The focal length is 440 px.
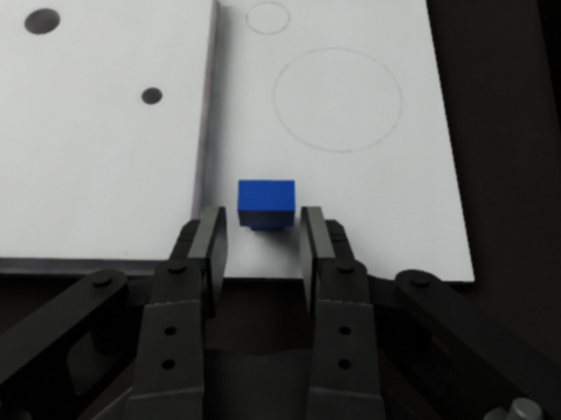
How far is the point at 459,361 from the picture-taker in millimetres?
95

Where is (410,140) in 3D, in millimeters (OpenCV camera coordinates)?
(59, -32, 200)

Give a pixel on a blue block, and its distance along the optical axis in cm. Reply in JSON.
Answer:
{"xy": [278, 198], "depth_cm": 15.8}

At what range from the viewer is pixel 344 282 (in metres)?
0.111

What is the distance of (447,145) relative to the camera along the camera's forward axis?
0.653 ft

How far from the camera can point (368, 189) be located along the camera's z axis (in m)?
0.189

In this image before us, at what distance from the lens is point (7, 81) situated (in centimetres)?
19.2

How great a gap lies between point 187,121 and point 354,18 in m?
0.110

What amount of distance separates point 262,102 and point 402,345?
0.437ft

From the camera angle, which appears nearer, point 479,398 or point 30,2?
point 479,398

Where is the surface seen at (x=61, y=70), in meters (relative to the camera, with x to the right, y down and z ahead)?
(-0.099, -0.063, 0.195)

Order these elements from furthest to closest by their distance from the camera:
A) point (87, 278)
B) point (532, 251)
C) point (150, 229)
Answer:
point (532, 251), point (150, 229), point (87, 278)

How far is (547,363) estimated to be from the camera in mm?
88

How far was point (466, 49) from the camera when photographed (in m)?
0.231

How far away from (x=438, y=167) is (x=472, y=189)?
0.019 metres

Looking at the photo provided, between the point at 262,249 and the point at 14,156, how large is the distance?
109mm

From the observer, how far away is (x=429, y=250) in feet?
0.586

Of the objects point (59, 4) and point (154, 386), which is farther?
point (59, 4)
